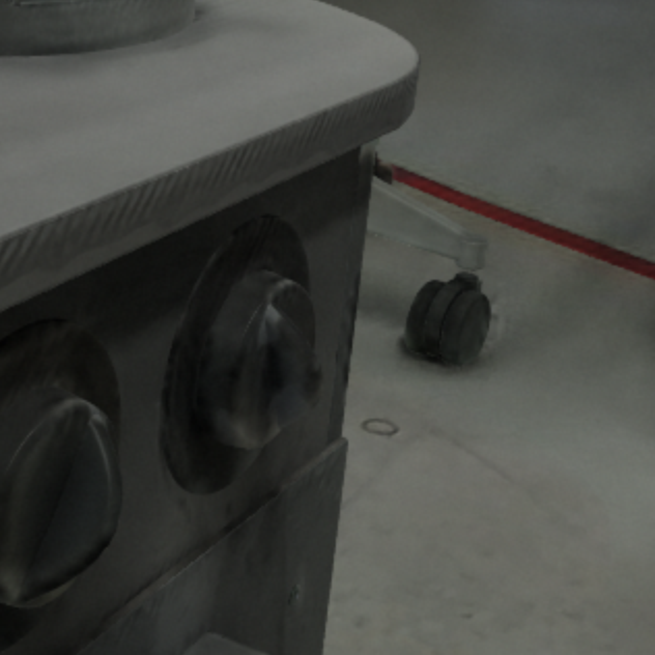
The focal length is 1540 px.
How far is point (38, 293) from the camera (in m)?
0.239
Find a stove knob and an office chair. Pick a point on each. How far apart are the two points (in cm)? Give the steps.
Stove knob: pixel (19, 494), depth ≈ 24.5 cm
Office chair: pixel (450, 336), depth ≈ 130.5 cm
Gap in the image plane ≈ 24.1 cm
Depth gap = 130.5 - 24.5 = 106.0 cm
Total distance = √(gap in the image plane² + depth gap²) = √(24.1² + 106.0²) = 108.7 cm
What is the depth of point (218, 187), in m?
0.281
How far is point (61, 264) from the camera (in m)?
0.242
